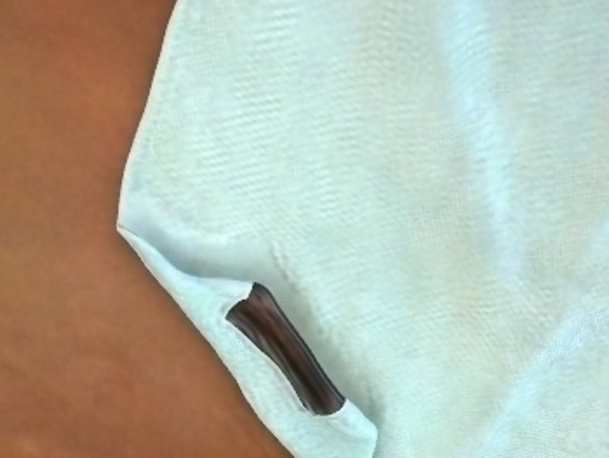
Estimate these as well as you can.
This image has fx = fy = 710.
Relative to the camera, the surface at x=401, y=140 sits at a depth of 21.6 cm.
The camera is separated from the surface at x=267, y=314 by 21.9 cm.
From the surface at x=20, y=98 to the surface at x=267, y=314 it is 9.8 cm.
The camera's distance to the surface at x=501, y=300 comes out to 22.6 cm.
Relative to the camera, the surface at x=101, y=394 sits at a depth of 24.9 cm.
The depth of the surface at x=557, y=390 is 23.9 cm.
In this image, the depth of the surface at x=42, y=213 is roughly 23.2 cm.
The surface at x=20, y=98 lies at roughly 22.2 cm from the camera.
